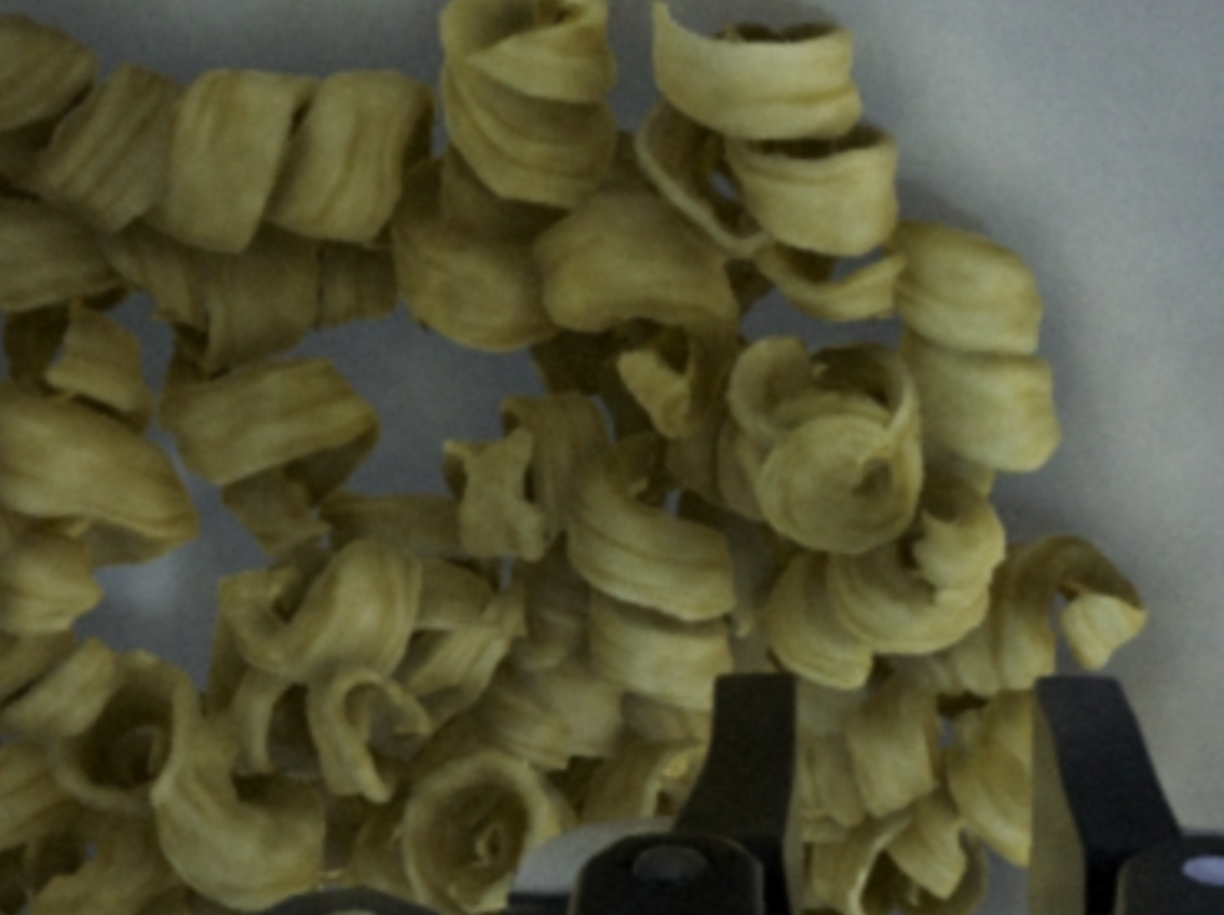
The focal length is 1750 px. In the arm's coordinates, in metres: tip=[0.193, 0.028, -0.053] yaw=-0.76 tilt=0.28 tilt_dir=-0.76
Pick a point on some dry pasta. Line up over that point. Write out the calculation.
Dry pasta: at (655, 581)
Going straight down, the gripper lands at: (801, 642)
Offset right in the picture ≈ -0.016 m
Offset up in the picture ≈ 0.008 m
Picture right, in the arm's axes = (cos(yaw), sin(yaw)) = (cos(-0.76), sin(-0.76)) = (0.725, -0.689)
Picture up, in the arm's axes = (-sin(yaw), cos(yaw)) = (0.689, 0.725)
Move = offset right × picture right + offset up × picture up = -0.016 × (0.725, -0.689) + 0.008 × (0.689, 0.725) = (-0.006, 0.017) m
New position = tip + move = (0.193, 0.028) + (-0.006, 0.017) = (0.187, 0.045) m
Distance to move = √((-0.006)² + 0.017²) = 0.018 m
Lined up before moving (within 0.02 m)? 0.018 < 0.02, so yes
